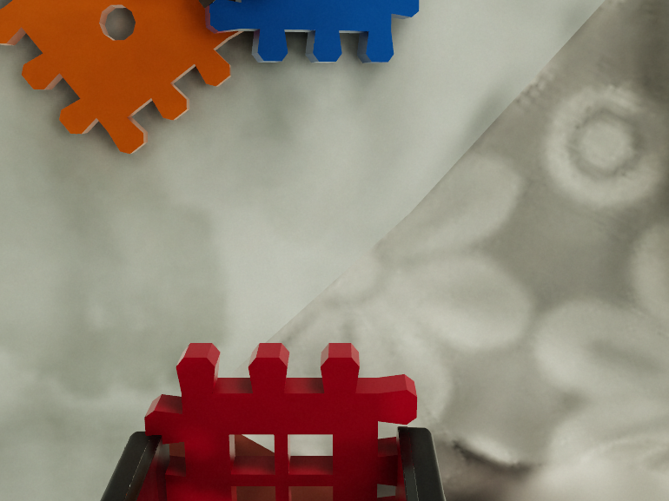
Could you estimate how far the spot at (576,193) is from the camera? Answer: Its depth is about 201 mm.
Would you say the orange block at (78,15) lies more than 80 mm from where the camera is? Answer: yes
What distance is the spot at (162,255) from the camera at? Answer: It's 197 mm away.
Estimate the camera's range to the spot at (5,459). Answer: The camera is 203 mm from the spot at (5,459).
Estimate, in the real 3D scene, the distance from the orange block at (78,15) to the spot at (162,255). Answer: My estimate is 58 mm.
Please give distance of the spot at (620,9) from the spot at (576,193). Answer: Close to 45 mm.
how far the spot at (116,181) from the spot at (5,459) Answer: Estimated: 75 mm.
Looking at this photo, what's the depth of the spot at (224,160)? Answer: Depth: 193 mm.
